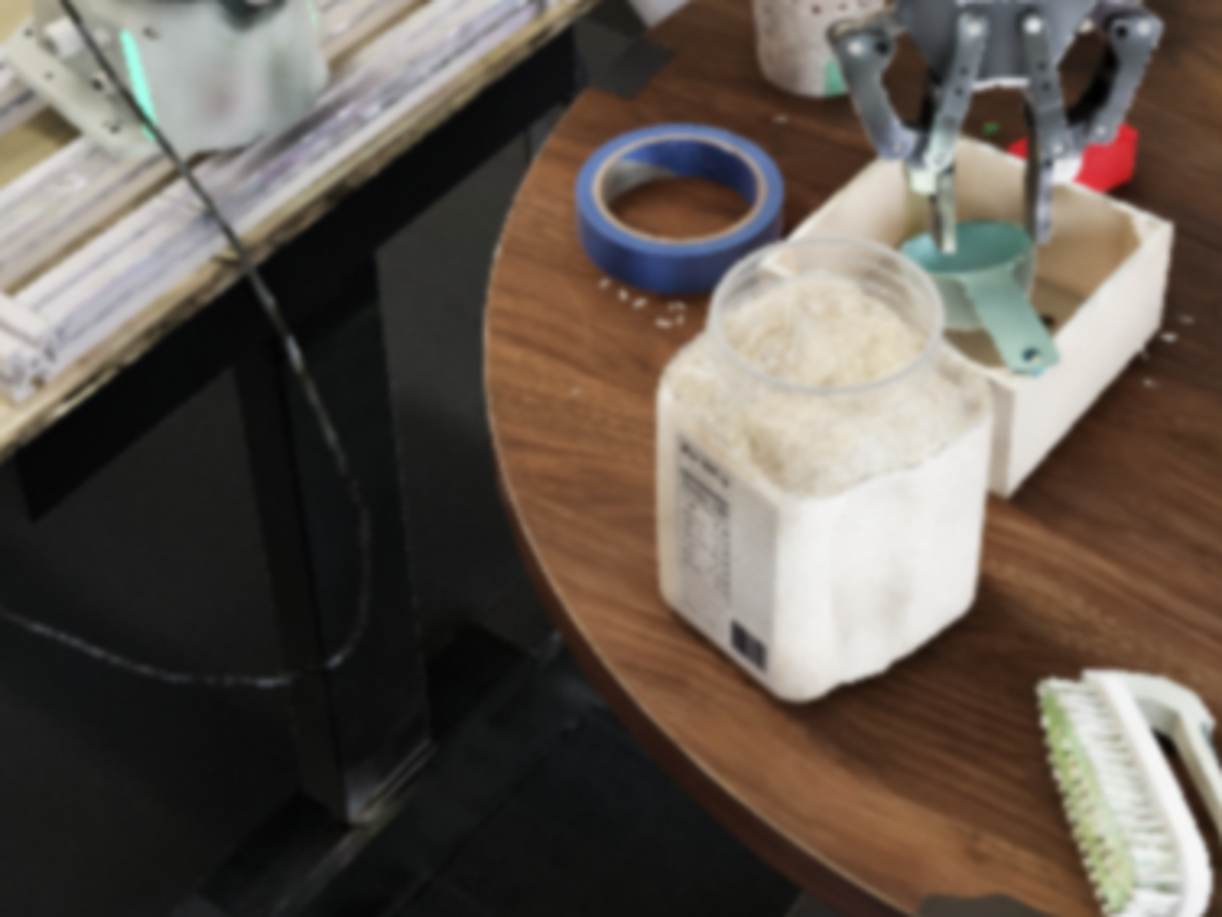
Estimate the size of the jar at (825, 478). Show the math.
Real size ≈ 17.5 cm
Edge pixels: (825, 234), (825, 691)
Size in pixels = 691 − 234 = 457 px
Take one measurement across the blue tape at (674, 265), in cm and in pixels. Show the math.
Real size ≈ 9.7 cm
Edge pixels: (575, 208), (782, 208)
Size in pixels = 782 − 575 = 207 px
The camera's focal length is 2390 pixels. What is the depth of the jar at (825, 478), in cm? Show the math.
Distance from the camera = focal length × real size ÷ size in pixels = 2390 × 17.5 ÷ 457 = 91.5 cm
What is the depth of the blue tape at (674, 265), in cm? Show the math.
Distance from the camera = focal length × real size ÷ size in pixels = 2390 × 9.7 ÷ 207 = 112.0 cm
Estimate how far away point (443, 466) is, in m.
2.45
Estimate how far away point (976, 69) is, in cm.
97.7
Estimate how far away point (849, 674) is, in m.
0.93
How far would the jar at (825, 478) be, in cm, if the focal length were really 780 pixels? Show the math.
Distance from the camera = focal length × real size ÷ size in pixels = 780 × 17.5 ÷ 457 = 29.9 cm
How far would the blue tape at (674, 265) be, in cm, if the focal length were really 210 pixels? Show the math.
Distance from the camera = focal length × real size ÷ size in pixels = 210 × 9.7 ÷ 207 = 9.8 cm
